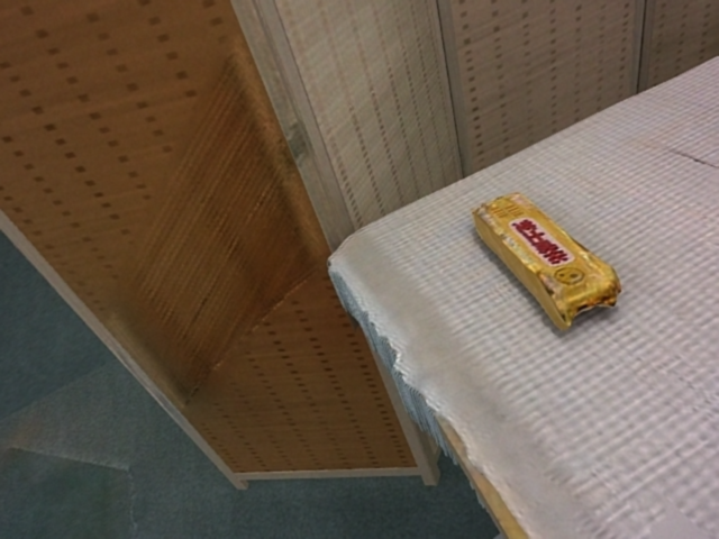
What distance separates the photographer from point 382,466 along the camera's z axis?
1163 mm

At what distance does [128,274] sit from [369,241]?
41.4cm

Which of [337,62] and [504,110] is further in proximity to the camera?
[504,110]

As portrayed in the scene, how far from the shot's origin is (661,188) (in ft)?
1.927

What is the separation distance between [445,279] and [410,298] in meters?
0.044

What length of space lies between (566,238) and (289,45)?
1.189 feet

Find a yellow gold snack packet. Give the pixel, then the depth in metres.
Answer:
(561, 294), 0.466 metres

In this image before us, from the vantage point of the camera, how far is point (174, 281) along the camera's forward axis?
0.835 metres

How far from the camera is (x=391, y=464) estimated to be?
1.152 meters

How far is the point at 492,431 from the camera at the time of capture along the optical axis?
0.429 m

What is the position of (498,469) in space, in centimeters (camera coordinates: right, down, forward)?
(10.6, 15.3, 40.5)

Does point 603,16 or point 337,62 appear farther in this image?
point 603,16

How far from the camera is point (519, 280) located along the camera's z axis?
54.3 centimetres

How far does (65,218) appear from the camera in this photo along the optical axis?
76.3 cm

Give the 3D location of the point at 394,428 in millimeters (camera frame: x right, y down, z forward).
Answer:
(70, 316, 1053)

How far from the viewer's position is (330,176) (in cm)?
68.7

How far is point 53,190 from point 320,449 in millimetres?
730

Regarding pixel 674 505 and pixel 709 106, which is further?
pixel 709 106
